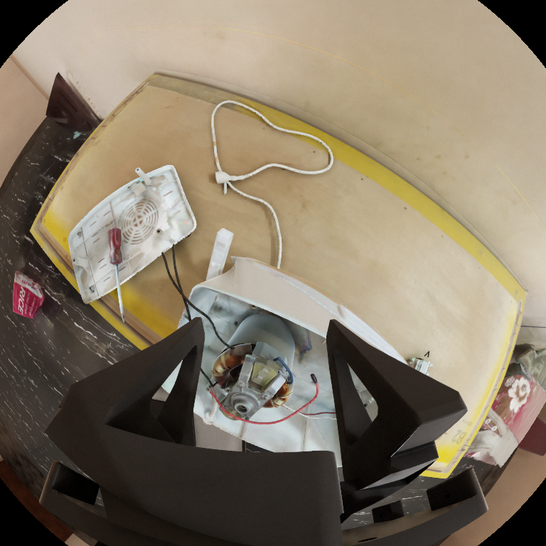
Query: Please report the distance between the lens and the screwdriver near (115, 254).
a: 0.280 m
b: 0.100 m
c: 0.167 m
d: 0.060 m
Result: a
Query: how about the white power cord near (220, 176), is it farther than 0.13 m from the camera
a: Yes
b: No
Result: a
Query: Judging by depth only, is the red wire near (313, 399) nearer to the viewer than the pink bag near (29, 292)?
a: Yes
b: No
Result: a
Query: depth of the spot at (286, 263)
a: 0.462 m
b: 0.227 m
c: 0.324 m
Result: c
